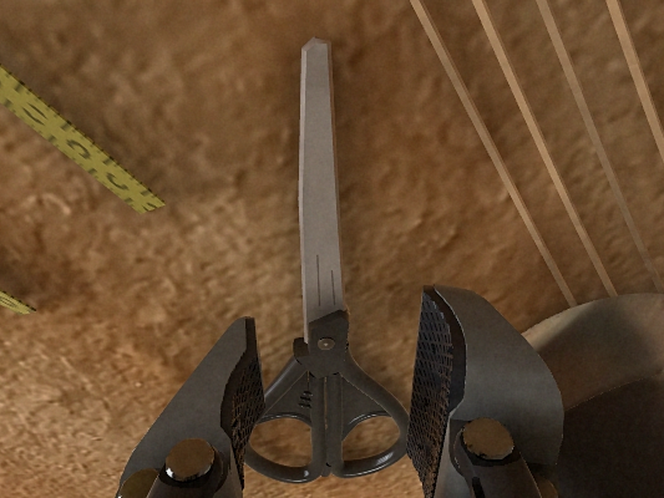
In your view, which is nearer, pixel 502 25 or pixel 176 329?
pixel 502 25

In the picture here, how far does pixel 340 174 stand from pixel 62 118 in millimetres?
62

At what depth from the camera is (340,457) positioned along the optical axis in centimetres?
18.4

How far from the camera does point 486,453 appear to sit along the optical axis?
0.074 meters

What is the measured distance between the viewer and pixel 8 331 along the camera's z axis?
141mm

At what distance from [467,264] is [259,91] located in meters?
0.079

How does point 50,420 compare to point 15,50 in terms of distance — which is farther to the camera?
point 50,420

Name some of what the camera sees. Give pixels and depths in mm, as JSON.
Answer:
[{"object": "yellow tape measure", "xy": [90, 153], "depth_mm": 104}, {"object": "thin tan strand", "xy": [492, 37], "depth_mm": 101}, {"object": "black handled scissors", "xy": [335, 355], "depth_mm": 146}]

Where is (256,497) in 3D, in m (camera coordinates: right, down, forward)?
(-0.034, 0.111, 0.211)

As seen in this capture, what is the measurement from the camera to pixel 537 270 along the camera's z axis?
0.481 feet

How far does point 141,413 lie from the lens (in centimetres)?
16.9

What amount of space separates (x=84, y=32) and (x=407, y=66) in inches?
2.68

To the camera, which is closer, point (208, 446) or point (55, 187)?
point (208, 446)

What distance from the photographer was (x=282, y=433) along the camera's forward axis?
0.184 m

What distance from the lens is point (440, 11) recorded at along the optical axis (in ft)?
0.327

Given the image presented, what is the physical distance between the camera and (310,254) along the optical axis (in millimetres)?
126

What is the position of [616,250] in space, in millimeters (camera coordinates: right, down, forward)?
(87, 1, 145)

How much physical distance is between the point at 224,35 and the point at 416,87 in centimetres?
4.4
